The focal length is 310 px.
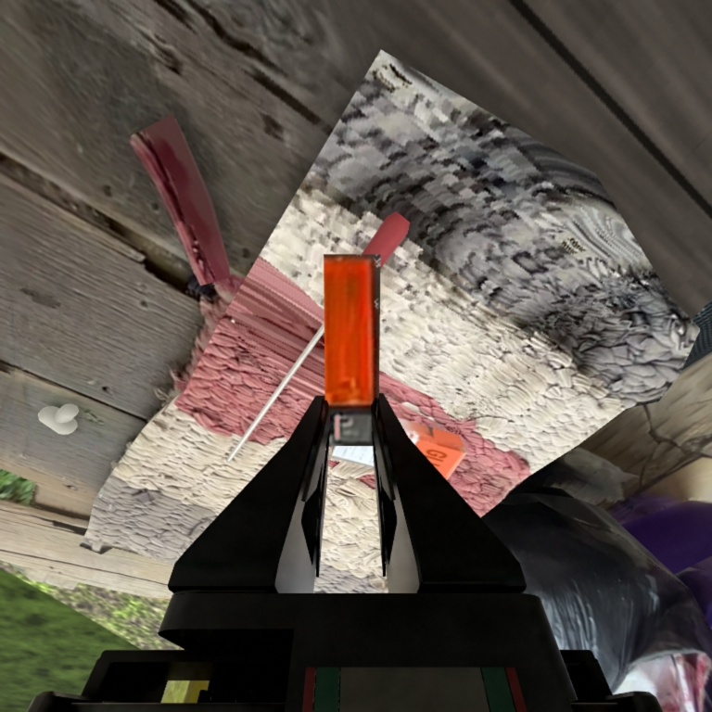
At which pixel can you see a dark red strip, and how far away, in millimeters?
(190,197), 178 millimeters

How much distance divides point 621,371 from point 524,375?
0.07m

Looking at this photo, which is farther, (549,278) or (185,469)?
(185,469)

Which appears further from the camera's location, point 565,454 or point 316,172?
point 565,454

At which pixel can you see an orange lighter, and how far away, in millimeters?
(358, 295), 123 millimeters

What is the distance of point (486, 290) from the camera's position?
201 millimetres

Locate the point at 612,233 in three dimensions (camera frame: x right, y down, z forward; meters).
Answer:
(0.153, -0.073, 0.187)

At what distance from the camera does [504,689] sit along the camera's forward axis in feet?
0.16

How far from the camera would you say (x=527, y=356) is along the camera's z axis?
0.737 ft

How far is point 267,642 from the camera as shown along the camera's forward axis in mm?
61

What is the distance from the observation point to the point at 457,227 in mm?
183

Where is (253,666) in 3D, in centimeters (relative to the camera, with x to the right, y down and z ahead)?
(-2.2, 6.7, 6.7)

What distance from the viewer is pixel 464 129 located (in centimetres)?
16.1

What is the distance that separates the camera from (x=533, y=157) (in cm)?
16.8

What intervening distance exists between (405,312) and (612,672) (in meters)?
0.37

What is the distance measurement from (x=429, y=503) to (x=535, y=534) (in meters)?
0.35

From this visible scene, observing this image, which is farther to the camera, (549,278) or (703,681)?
(703,681)

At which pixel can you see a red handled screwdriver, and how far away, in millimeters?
(395, 225), 169 millimeters

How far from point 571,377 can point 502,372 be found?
5.3 cm

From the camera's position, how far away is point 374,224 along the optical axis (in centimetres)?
18.1
